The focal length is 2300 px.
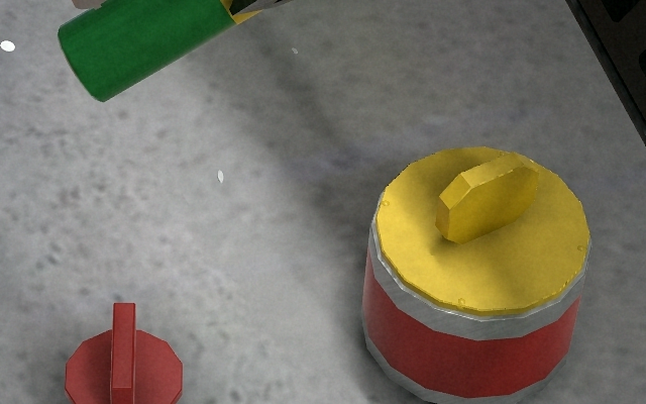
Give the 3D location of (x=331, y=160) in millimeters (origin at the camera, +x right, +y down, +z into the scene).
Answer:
(2, -11, 582)

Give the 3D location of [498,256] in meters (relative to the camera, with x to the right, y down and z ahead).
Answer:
(0.039, 0.012, 0.516)

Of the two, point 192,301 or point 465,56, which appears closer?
point 192,301

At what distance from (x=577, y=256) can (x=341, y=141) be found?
91 mm

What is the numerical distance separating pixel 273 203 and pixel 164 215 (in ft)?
0.090

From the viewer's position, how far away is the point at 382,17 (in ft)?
2.022

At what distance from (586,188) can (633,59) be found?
0.239m

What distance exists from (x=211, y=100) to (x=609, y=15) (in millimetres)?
258

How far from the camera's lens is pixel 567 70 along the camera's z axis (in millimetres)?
607

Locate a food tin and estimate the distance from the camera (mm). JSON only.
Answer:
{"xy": [431, 344], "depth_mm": 518}

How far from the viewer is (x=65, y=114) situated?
0.587m

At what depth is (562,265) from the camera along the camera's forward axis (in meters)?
0.515

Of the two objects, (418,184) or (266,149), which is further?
(266,149)

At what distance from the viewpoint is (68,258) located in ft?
1.827

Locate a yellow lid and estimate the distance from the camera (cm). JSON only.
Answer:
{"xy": [468, 206], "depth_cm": 50.8}

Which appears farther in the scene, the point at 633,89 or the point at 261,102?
the point at 261,102

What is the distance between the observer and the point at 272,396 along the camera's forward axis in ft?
1.750

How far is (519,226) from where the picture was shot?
522 millimetres

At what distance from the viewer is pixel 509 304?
0.507m
